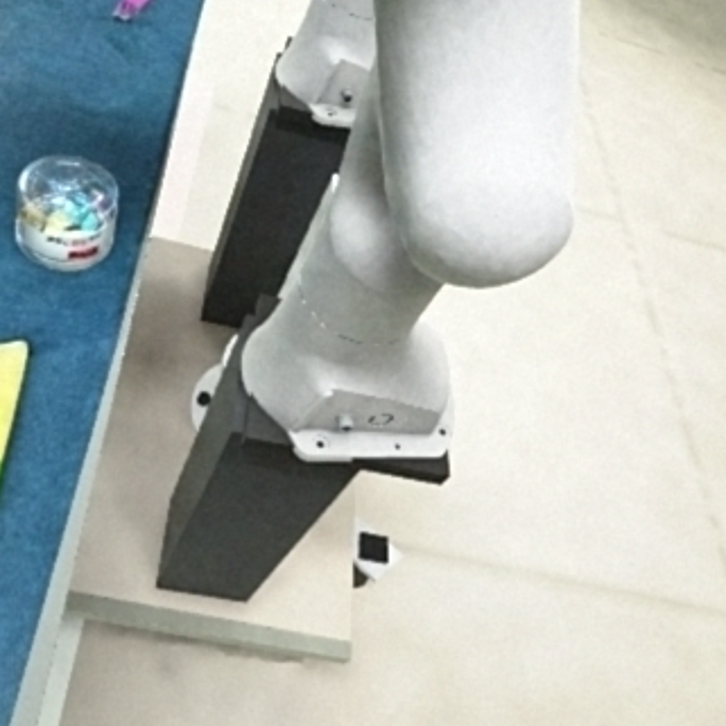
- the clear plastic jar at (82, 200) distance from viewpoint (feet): 2.2
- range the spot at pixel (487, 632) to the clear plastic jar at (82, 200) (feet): 3.8
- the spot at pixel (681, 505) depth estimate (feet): 6.1
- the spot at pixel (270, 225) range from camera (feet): 3.8
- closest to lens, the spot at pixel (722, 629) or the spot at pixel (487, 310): spot at pixel (722, 629)
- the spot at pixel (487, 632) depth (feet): 4.9
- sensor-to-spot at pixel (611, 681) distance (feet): 5.0
